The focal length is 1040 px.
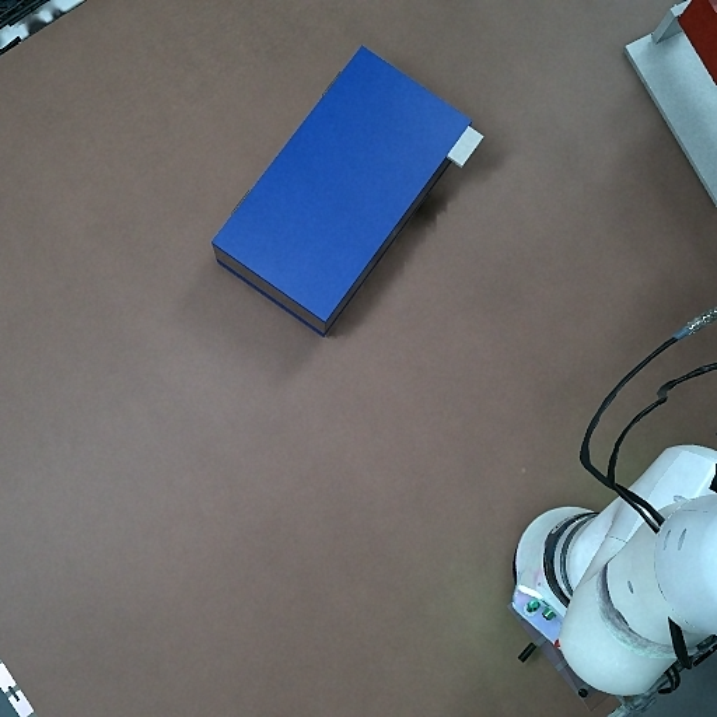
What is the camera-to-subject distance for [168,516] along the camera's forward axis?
1.345m

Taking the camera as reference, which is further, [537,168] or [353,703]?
[537,168]

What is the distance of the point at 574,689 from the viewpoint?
1.337 m

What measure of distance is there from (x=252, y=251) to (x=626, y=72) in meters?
0.613

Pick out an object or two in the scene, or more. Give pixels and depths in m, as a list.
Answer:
- large rectangular box [319, 181]: 1.326 m

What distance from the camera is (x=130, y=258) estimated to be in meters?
1.403

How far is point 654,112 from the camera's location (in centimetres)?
148.0

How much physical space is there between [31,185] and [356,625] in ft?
2.398

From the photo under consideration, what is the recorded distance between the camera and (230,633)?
4.343 ft

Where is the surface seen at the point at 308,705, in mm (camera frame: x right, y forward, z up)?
(-63, 1314, -438)

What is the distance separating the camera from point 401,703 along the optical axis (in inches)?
51.96

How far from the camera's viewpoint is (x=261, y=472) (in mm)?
1362

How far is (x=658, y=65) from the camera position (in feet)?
4.854

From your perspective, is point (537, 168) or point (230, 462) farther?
point (537, 168)

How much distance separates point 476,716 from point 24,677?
1.875ft

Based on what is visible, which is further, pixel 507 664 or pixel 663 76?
pixel 663 76

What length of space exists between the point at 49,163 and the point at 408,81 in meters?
0.499

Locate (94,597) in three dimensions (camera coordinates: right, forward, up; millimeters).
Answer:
(-336, 1323, -304)
